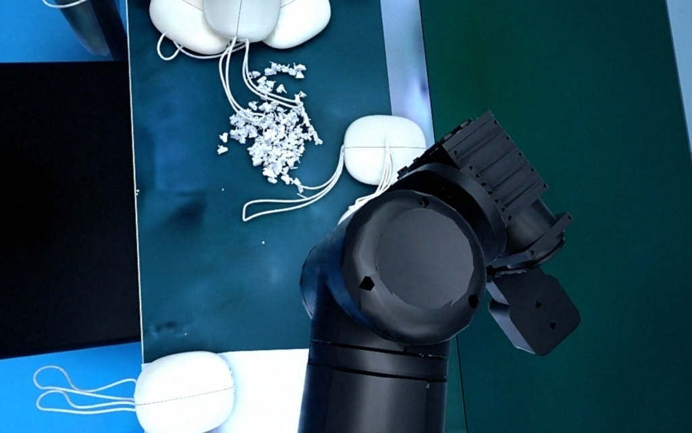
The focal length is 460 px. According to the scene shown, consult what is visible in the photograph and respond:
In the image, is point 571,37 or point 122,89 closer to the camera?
point 571,37

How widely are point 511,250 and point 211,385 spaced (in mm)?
366

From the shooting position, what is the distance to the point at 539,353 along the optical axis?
1.087ft

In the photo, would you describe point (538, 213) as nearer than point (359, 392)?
No

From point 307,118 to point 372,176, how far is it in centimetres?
10.8

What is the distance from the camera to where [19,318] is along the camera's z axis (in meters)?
0.85

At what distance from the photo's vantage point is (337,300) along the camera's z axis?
22.2 centimetres

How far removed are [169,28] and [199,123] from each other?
112mm

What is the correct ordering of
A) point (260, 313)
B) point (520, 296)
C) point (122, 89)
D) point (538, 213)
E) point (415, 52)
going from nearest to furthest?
1. point (538, 213)
2. point (520, 296)
3. point (260, 313)
4. point (415, 52)
5. point (122, 89)

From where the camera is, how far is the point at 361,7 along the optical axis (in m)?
0.60

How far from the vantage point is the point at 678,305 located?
2.097 feet

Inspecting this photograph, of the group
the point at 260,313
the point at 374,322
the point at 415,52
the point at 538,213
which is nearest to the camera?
the point at 374,322

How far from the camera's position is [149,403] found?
48.1 cm

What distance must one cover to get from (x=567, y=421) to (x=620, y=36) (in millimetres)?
551

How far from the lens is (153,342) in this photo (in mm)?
513

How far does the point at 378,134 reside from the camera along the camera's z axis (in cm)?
55.9

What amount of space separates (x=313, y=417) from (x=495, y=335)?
1.399 ft

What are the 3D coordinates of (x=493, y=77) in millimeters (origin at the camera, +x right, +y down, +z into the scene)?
(203, -191, 626)

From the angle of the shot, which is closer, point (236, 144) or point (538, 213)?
point (538, 213)

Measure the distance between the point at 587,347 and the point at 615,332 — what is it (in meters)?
0.05

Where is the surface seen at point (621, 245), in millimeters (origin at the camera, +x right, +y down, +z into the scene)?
(383, 40, 633)

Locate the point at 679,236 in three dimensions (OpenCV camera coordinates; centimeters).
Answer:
(47.8, 2.9, 65.2)

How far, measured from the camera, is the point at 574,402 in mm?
595
